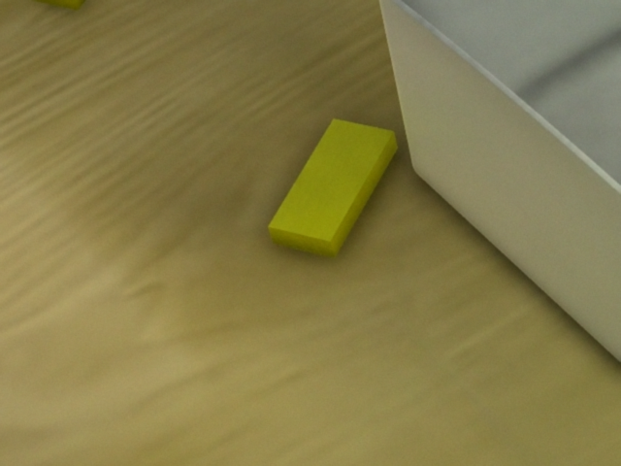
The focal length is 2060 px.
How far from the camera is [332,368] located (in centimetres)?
55.9

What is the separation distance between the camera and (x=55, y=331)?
0.586 m

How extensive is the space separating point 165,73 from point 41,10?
0.059 metres

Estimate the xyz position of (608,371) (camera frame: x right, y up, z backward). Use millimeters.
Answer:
(79, -36, -541)

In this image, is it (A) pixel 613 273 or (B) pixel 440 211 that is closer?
(A) pixel 613 273

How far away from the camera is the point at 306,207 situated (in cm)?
59.1

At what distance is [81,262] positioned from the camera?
1.977 ft

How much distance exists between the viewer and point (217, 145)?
0.625m

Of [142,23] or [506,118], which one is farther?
[142,23]

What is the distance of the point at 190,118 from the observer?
63.5 cm

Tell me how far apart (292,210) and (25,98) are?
0.113m

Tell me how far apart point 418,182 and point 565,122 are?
46mm

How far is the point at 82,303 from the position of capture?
592 mm

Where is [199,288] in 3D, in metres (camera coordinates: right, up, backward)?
(-0.032, -0.016, -0.587)

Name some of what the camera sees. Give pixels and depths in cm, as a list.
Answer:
- yellow block (346, 192): 59.2 cm

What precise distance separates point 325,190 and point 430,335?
59 millimetres

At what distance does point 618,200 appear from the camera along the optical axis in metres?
0.487

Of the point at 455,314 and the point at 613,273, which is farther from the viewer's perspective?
the point at 455,314
